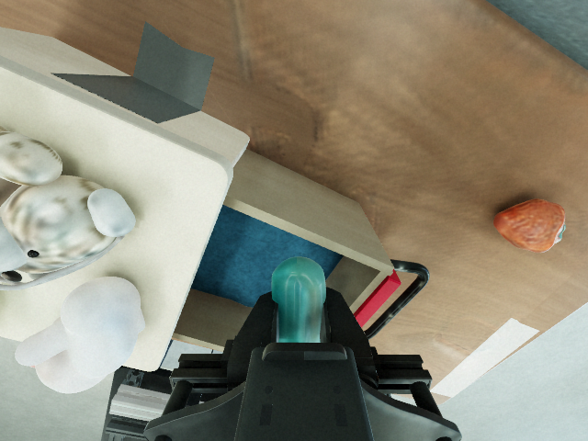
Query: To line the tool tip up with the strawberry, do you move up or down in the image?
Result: up
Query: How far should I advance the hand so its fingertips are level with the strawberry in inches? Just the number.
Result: 2.4
